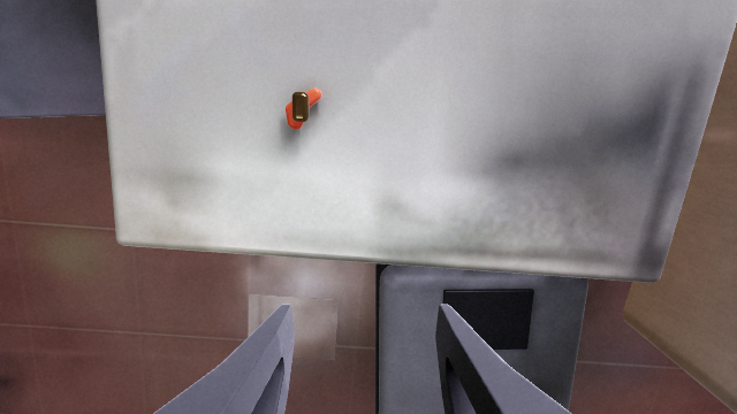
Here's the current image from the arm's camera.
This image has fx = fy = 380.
closest between the point at 291,266 and the small block at pixel 299,99: The small block at pixel 299,99.
more distant of the point at 75,100 / the point at 530,114: The point at 75,100.
Euclidean distance the point at 730,380 to the small block at pixel 299,99: 36.0 cm.
depth reading for the point at 411,27: 18.4 cm.
